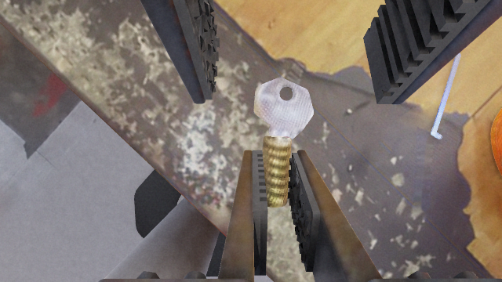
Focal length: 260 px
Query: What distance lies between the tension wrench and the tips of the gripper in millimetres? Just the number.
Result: 182
